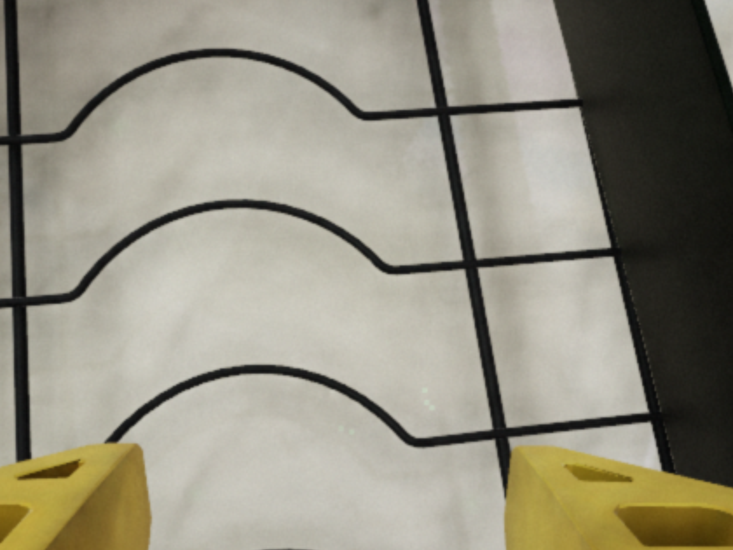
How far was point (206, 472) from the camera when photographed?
0.195m

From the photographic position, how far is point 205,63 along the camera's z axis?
9.00 inches

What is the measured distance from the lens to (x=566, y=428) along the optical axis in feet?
0.589

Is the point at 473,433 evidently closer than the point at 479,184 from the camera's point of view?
Yes

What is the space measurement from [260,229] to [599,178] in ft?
0.253

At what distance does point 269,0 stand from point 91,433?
0.383ft

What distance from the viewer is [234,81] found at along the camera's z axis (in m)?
0.228

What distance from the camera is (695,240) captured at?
16.4cm

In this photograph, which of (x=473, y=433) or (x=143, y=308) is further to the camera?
(x=143, y=308)

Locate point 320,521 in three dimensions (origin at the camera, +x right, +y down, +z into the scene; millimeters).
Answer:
(-10, 52, 195)

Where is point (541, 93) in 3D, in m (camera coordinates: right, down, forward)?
(0.045, -0.046, 0.237)

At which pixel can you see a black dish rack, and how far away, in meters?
(643, 21), 0.176 meters

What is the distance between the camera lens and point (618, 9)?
0.607 ft

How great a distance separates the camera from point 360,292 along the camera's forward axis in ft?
0.699

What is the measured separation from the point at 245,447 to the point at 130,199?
6.4cm

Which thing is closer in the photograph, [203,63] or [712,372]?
[712,372]

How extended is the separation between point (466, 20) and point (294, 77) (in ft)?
0.160

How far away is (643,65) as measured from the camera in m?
0.177
